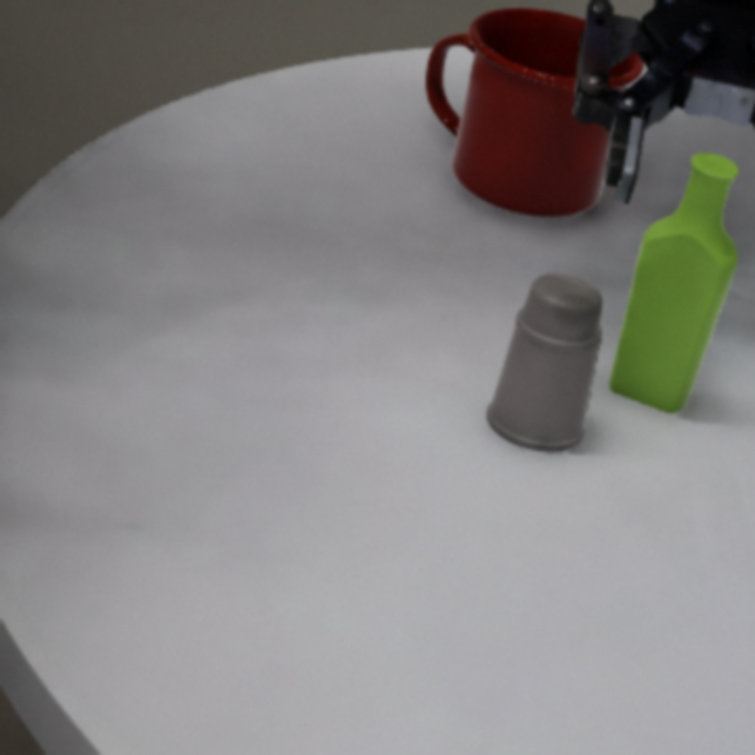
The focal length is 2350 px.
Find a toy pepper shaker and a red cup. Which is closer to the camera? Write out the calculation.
Toy pepper shaker: pixel (531, 368), depth: about 99.9 cm
Red cup: pixel (502, 131), depth: about 118.7 cm
Depths: 99.9 < 118.7
Closer to the camera: toy pepper shaker
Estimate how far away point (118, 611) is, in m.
0.85
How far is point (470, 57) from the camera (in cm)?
137.7
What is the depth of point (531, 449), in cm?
101.4
